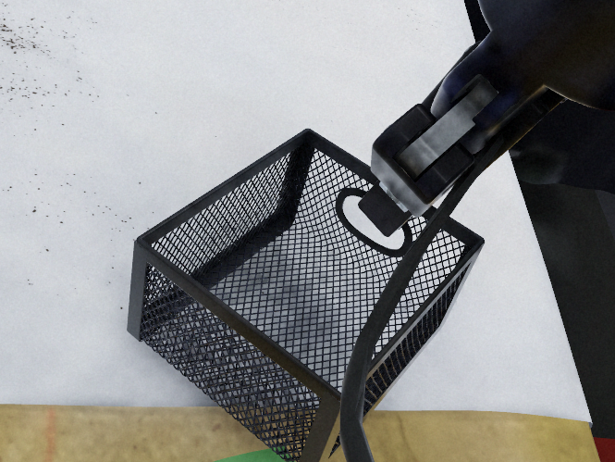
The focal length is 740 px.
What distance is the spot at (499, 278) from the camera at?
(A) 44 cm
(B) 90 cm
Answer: (A) 44 cm
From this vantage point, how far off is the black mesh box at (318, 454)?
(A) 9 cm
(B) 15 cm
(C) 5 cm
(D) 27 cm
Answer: (D) 27 cm
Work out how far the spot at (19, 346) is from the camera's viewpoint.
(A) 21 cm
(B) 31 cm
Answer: (B) 31 cm
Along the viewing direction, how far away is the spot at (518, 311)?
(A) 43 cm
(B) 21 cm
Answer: (A) 43 cm
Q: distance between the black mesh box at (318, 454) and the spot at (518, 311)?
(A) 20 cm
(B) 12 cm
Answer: (A) 20 cm
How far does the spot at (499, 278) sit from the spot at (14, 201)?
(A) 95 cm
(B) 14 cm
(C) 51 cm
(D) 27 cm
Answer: (D) 27 cm
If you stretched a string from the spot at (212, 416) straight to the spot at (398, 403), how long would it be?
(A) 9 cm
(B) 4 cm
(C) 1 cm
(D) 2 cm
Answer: (A) 9 cm
